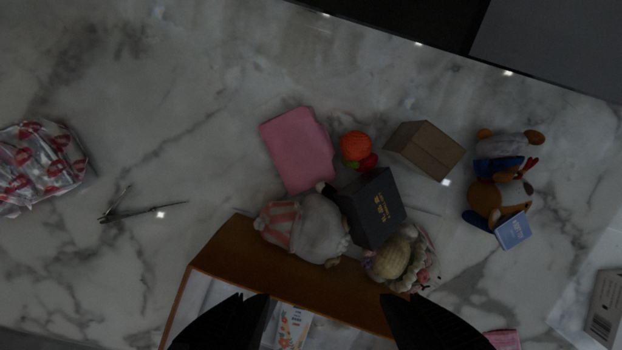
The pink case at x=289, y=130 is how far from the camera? 0.240 m
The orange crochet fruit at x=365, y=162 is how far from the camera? 0.240 m
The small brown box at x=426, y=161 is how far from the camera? 0.211 m
